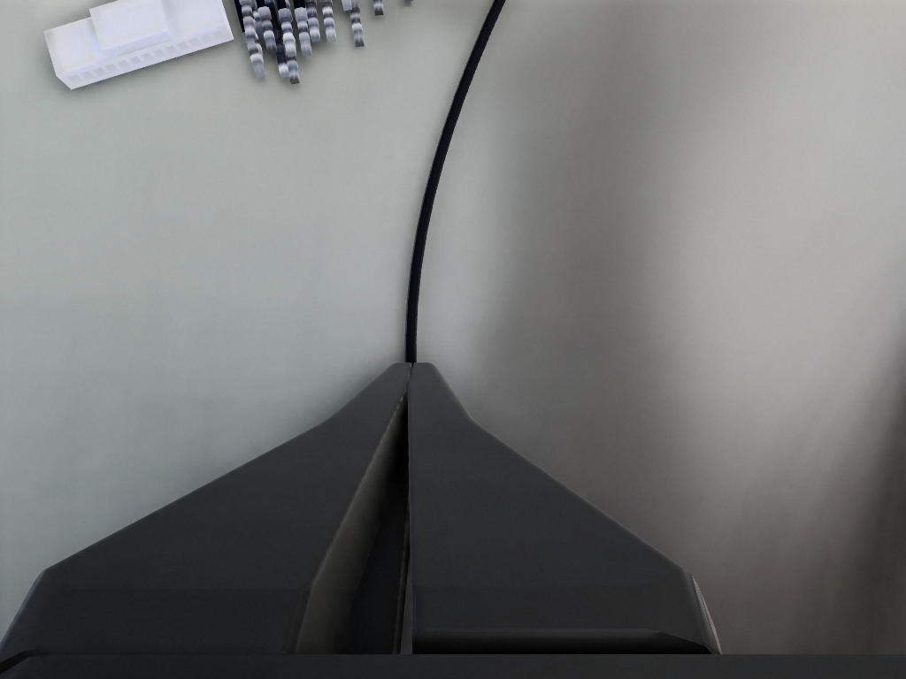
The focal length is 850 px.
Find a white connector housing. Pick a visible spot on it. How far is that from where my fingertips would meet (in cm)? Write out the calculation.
Where the fingertips would meet: pixel (414, 397), depth ≈ 13.1 cm
White connector housing: pixel (78, 57), depth ≈ 13.5 cm
Forward = object depth − fingertip depth = 13.5 − 13.1 = 0.4 cm
Right of the fingertips ≈ -5.4 cm
Down from the fingertips ≈ -5.4 cm
Total distance = √(forward² + right² + down²) = √(0.4² + (-5.4)² + (-5.4)²) = 7.6 cm
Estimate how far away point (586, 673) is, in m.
0.050
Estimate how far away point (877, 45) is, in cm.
14.2
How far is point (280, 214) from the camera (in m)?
0.139
